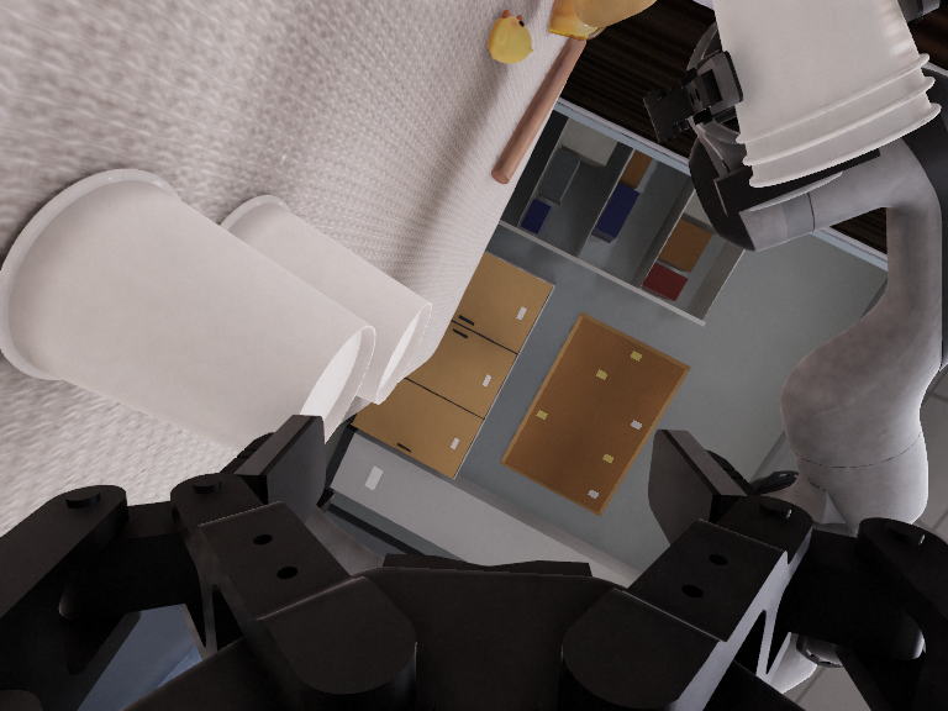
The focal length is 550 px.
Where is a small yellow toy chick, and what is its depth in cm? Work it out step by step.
Pixel: (507, 48)
Endpoints: (491, 31), (531, 47)
Size in pixels = √((531 - 491)² + (47 - 31)²) = 43 px
Real size ≈ 3.4 cm
Distance = focal length × real size / size in pixels = 550 × 3.4 / 43 = 43.5 cm
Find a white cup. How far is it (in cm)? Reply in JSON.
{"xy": [843, 152], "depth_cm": 22.4}
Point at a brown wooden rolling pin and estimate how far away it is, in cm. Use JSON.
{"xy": [503, 173], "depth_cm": 69.2}
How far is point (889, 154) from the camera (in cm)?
40.0
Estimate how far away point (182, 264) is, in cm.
15.3
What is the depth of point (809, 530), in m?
0.09
